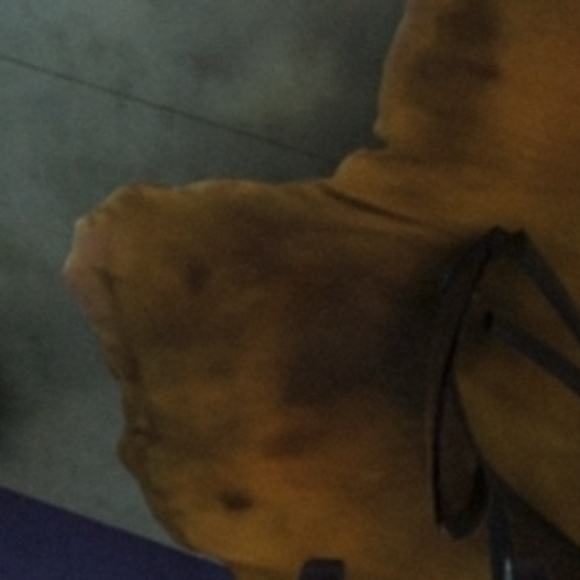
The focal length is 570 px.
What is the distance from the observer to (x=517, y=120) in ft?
0.324

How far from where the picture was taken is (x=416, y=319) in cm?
15.3

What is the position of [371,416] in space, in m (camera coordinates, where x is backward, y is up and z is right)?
(-0.183, -0.034, 0.027)

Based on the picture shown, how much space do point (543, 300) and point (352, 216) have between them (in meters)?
0.066

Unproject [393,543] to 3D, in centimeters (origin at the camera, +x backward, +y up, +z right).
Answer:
(-20.9, -7.6, 3.7)

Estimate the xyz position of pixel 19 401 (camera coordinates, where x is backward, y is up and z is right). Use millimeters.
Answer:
(-290, -37, -103)

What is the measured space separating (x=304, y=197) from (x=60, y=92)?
0.104m

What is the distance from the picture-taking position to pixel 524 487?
0.187 meters

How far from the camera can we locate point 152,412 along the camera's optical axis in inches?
6.99

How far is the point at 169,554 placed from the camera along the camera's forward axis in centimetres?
35.2

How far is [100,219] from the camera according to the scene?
0.458 ft

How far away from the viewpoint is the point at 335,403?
0.179 m

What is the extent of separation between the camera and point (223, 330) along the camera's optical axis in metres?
0.161

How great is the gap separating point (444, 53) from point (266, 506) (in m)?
0.150

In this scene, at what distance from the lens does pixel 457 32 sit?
84mm
